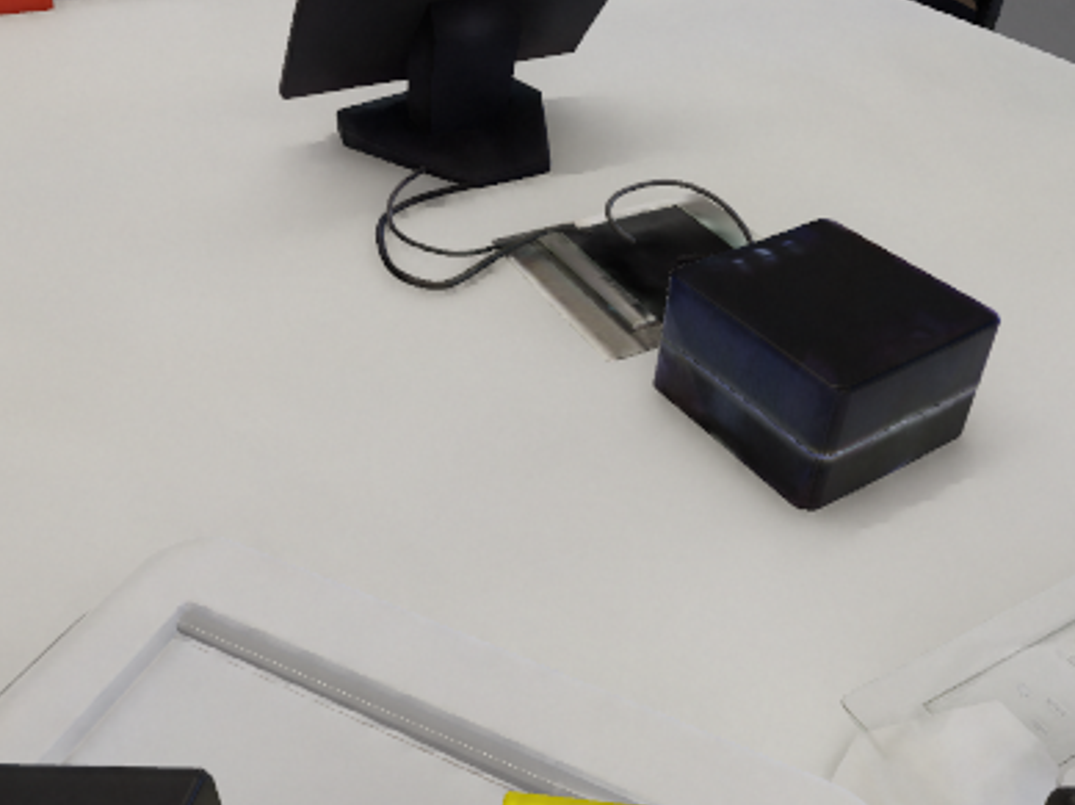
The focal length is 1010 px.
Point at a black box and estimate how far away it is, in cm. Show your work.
Pixel: (761, 336)
Edge pixels: (669, 281), (950, 439)
Apparent size = sqrt((950 - 669)**2 + (439 - 281)**2) = 322 px
Physical size ~ 15.9 cm
Depth = focal length * physical size / apparent size = 1010 * 15.9 / 322 = 49.9 cm
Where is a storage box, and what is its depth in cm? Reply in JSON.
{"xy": [556, 784], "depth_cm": 22.6}
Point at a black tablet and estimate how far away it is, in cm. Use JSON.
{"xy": [360, 23], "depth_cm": 70.0}
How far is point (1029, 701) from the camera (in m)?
0.386
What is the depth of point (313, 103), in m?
0.853
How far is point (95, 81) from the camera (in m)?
0.879
